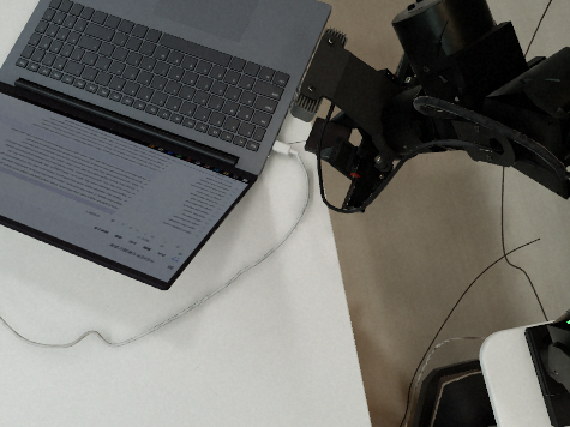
Operator: Where along the depth axis is the laptop at pixel (119, 158), counting from the camera in centimeters? Format: JSON
Robot: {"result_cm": 55.6}
Operator: how far away is the spot at (310, 240) from the camera in this shot
Give it in centimeters. Format: JSON
Robot: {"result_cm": 57.7}
Operator: Tell which is farther away: the spot at (226, 148) or the spot at (523, 13). Format: JSON
Robot: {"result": "spot at (523, 13)"}
Operator: what depth is the spot at (225, 198) at
Give it in centimeters. Format: JSON
Robot: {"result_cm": 53.8}
Operator: What distance separates the spot at (318, 322) from the spot at (225, 198) in centimeters? Format: JSON
Robot: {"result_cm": 16.5}
Operator: Depth of the spot at (318, 322) from the viewer in centimeters? Format: JSON
Robot: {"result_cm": 55.2}
Operator: the depth at the spot at (309, 401) in centimeters? Format: JSON
Robot: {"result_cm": 53.1}
Operator: If you stretched a string from the spot at (113, 407) straight to the laptop at pixel (119, 158), how long would it be in centimeters? Format: JSON
Robot: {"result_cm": 26.3}
